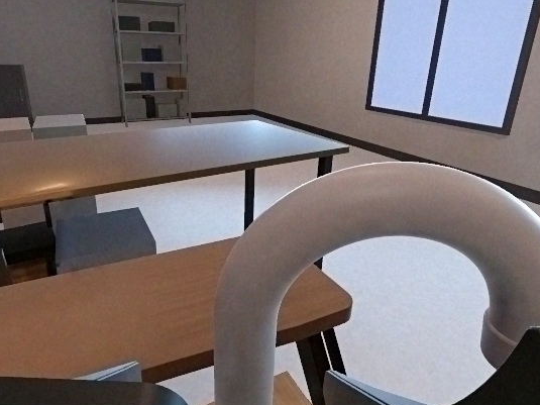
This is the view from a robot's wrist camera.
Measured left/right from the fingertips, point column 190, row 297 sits 4.3 centimeters left.
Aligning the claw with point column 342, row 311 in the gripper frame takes 8.3 centimeters right and 8.0 centimeters down.
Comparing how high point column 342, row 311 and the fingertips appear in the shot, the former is higher.
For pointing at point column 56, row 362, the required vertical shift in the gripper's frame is down.
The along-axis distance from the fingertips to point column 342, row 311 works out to 12.7 centimeters.
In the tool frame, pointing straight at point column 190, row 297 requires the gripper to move down.
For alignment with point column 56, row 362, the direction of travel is left.
